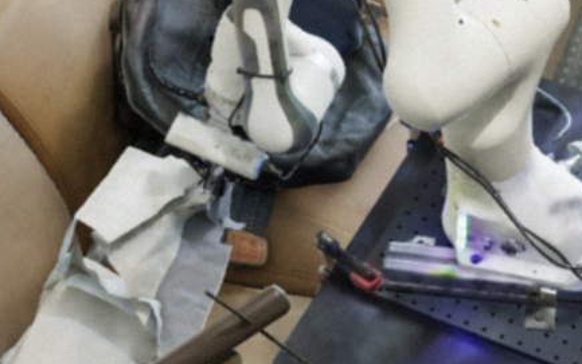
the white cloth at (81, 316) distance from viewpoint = 2.77 metres
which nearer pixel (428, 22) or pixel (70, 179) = pixel (428, 22)
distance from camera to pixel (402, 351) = 2.44 metres
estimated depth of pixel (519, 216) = 2.36 metres
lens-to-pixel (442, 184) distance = 2.58 metres
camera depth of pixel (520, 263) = 2.42 metres
